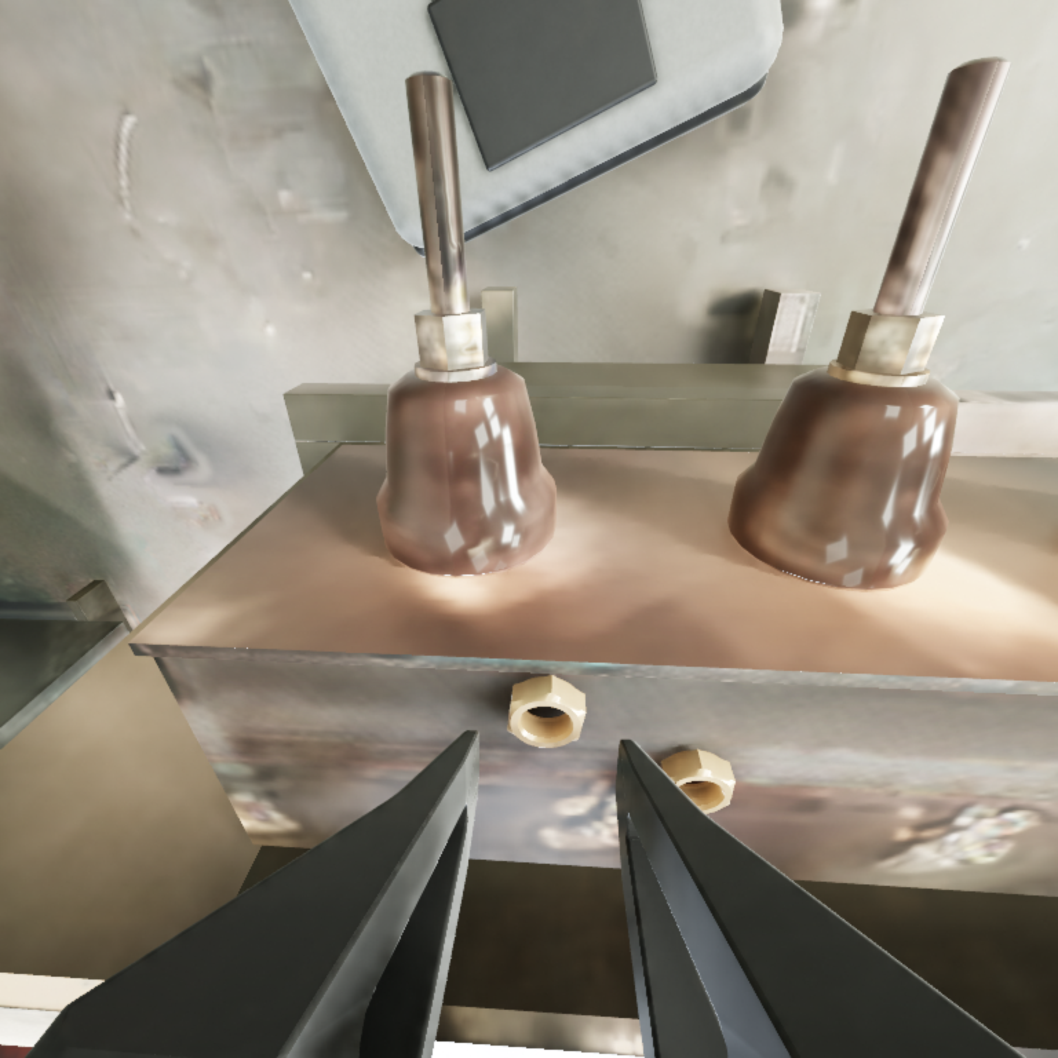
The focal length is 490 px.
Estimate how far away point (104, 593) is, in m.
1.18
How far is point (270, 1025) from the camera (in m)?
0.04
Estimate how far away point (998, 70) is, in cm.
9.3
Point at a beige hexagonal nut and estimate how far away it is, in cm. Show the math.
Location: (544, 690)
Edges: (509, 706), (583, 716)
Size in pixels = √((583 − 509)² + (716 − 706)²) = 75 px
Actual size ≈ 1.6 cm
Distance = focal length × actual size ÷ size in pixels = 490 × 1.6 ÷ 75 = 10.5 cm
